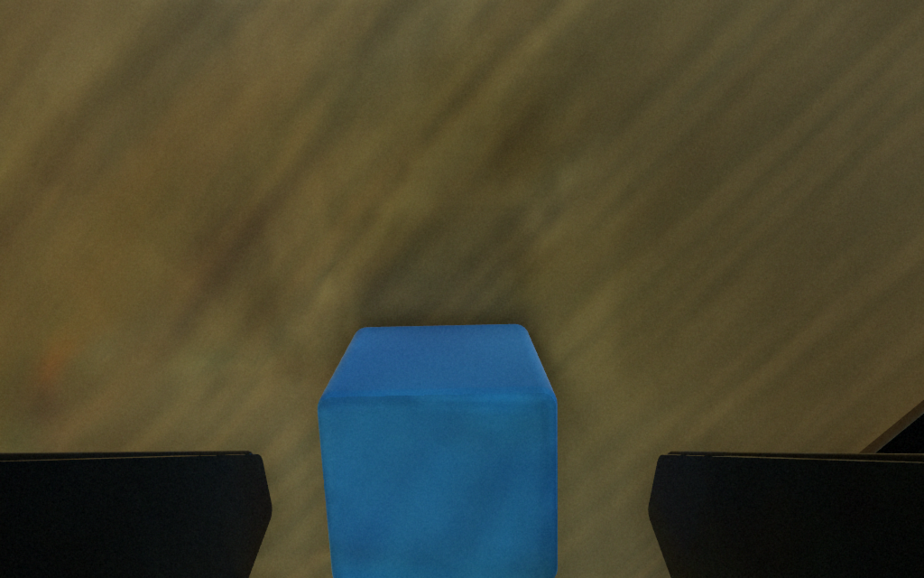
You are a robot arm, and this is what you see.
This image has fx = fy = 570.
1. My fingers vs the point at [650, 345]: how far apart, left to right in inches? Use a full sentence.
Compared with the fingertips, the point at [650, 345] sits off to the side by 1.3 inches to the right.
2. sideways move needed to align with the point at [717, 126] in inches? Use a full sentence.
The left/right displacement of the point at [717, 126] relative to the tool tip is 1.7 inches to the right.
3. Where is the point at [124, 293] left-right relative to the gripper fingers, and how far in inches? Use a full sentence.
The lateral move that lines the hand up with the point at [124, 293] is 2.3 inches to the left.
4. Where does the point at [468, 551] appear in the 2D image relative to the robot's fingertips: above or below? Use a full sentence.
The point at [468, 551] appears below the robot's fingertips in the 2D image.
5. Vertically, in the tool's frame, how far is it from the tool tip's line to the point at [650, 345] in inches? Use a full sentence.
In the eye-in-hand camera, the up/down gap between the gripper's aim and the point at [650, 345] is 0.3 inches up.
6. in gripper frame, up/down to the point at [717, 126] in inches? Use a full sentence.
Viewed through the wrist-mounted camera, the point at [717, 126] is displaced vertically from the gripper's boresight by 1.7 inches up.
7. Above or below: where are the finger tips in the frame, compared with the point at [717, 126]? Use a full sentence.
In the frame, the finger tips are below the point at [717, 126].
